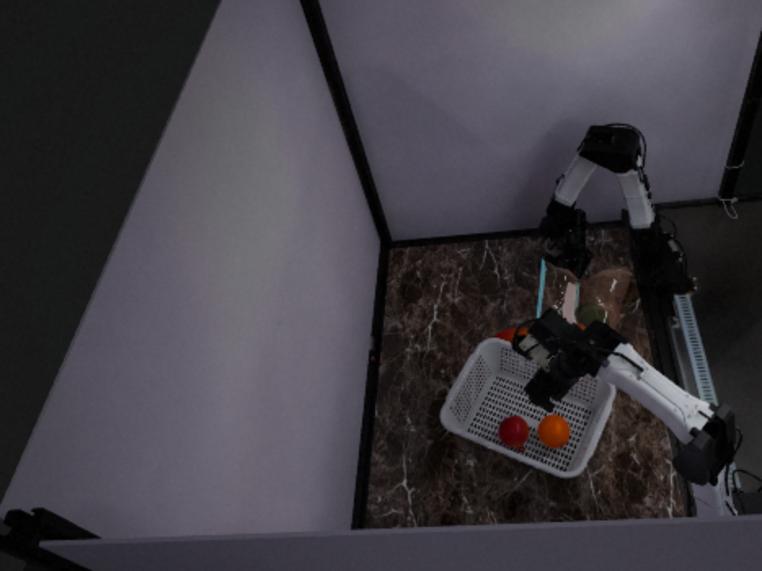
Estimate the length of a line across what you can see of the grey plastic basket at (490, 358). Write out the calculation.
Real size ≈ 35.6 cm
Opposite edges: (457, 377), (600, 435)
Size in pixels = √((600 − 457)² + (435 − 377)²) = 154 px
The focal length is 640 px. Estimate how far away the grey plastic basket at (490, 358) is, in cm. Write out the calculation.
Distance from the camera = focal length × real size ÷ size in pixels = 640 × 35.6 ÷ 154 = 147.9 cm
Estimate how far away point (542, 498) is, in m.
1.424
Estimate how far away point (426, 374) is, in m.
1.651
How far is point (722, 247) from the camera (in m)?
1.775
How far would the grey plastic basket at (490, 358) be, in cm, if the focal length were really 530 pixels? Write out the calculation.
Distance from the camera = focal length × real size ÷ size in pixels = 530 × 35.6 ÷ 154 = 122.5 cm
